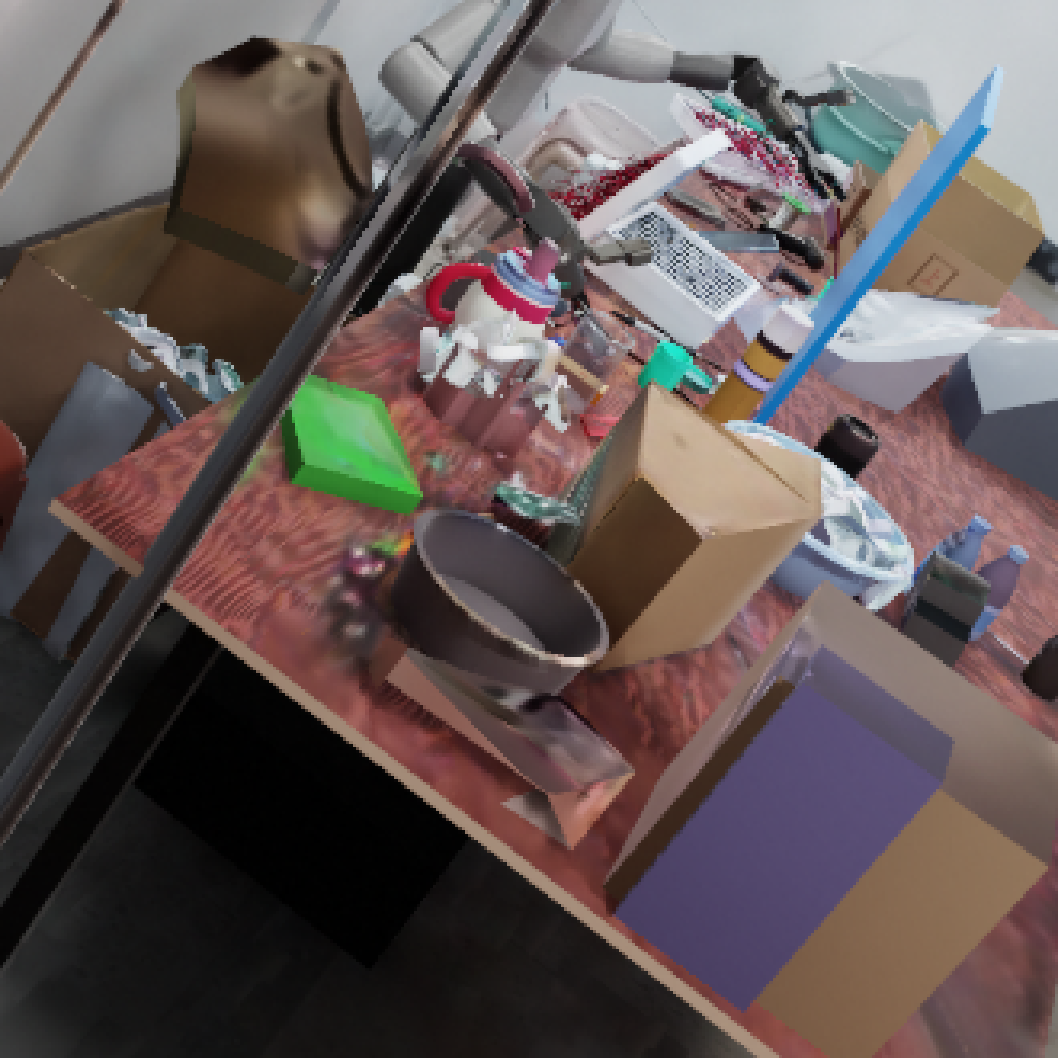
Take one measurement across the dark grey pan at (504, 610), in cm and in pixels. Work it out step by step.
Actual size: about 25.5 cm
Edges: (401, 566), (608, 644)
Apparent size = sqrt((608 - 401)^2 + (644 - 566)^2) = 221 px
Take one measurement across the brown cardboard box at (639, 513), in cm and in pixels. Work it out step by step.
Actual size: about 29.0 cm
Edges: (580, 466), (747, 599)
Apparent size = sqrt((747 - 580)^2 + (599 - 466)^2) = 213 px
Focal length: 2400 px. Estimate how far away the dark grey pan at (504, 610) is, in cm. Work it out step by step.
Distance from the camera = focal length * actual size / apparent size = 2400 * 25.5 / 221 = 276.9 cm
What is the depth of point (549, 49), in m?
3.843
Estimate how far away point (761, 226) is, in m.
4.890
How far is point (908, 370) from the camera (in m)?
4.379
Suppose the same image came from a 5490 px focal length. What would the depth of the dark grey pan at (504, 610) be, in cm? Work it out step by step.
Distance from the camera = focal length * actual size / apparent size = 5490 * 25.5 / 221 = 633.5 cm
